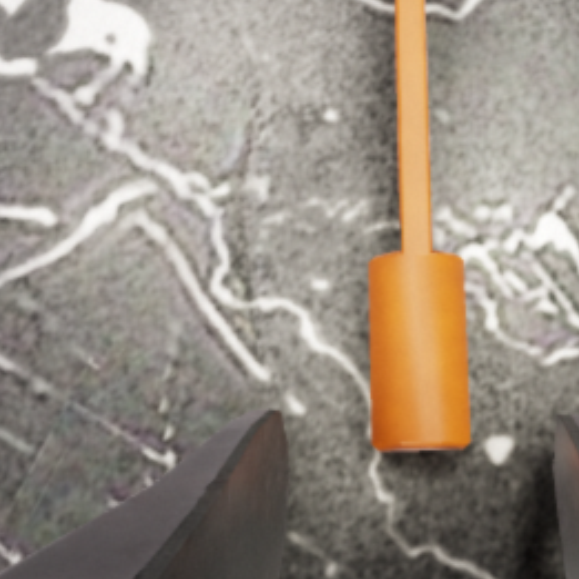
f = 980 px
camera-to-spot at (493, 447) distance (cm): 16
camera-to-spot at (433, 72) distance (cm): 17
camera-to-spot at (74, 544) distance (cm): 10
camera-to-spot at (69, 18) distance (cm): 18
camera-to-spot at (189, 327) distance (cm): 17
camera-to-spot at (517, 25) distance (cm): 17
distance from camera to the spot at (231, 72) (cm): 17
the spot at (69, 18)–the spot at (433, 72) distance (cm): 7
